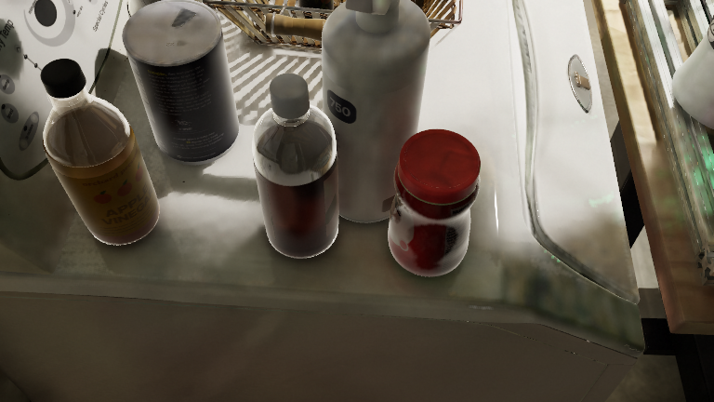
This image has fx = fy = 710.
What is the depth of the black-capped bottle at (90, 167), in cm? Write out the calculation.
Real size ≈ 6.8 cm
Edges: (59, 179), (140, 150)
Apparent size = √((140 - 59)² + (179 - 150)²) = 86 px
Depth = focal length × real size / apparent size = 710 × 6.8 / 86 = 56.1 cm
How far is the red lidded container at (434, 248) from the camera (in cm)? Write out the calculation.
Real size ≈ 6.9 cm
Edges: (389, 215), (470, 229)
Apparent size = √((470 - 389)² + (229 - 215)²) = 82 px
Depth = focal length × real size / apparent size = 710 × 6.9 / 82 = 59.7 cm
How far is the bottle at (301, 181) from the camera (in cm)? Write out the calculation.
Real size ≈ 6.6 cm
Edges: (257, 186), (338, 178)
Apparent size = √((338 - 257)² + (186 - 178)²) = 81 px
Depth = focal length × real size / apparent size = 710 × 6.6 / 81 = 57.9 cm
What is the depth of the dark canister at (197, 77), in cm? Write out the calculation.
Real size ≈ 8.3 cm
Edges: (141, 96), (228, 67)
Apparent size = √((228 - 141)² + (96 - 67)²) = 92 px
Depth = focal length × real size / apparent size = 710 × 8.3 / 92 = 64.1 cm
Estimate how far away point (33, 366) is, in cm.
80.1
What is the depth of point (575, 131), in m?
0.803
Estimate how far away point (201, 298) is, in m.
0.645
